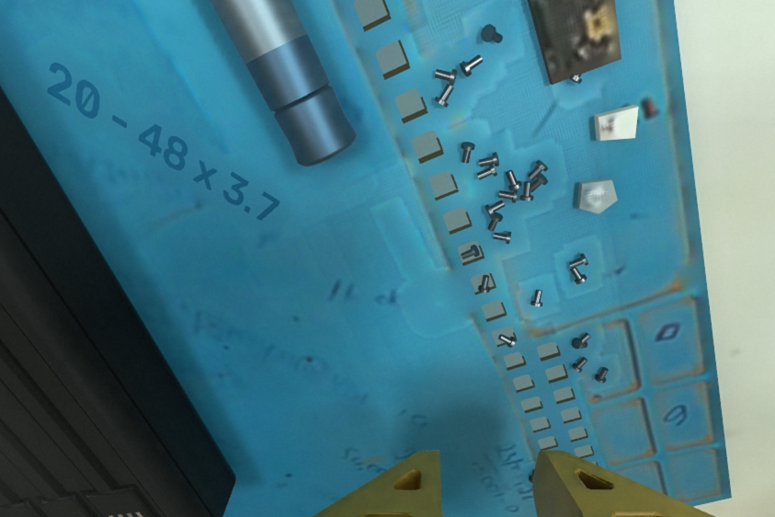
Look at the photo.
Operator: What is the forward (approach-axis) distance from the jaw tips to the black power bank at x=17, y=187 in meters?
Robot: 0.014m
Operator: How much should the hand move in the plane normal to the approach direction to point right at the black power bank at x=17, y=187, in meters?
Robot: left by 0.088m; up by 0.059m
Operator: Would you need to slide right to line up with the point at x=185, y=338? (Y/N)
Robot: N
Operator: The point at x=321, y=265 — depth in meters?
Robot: 0.105m
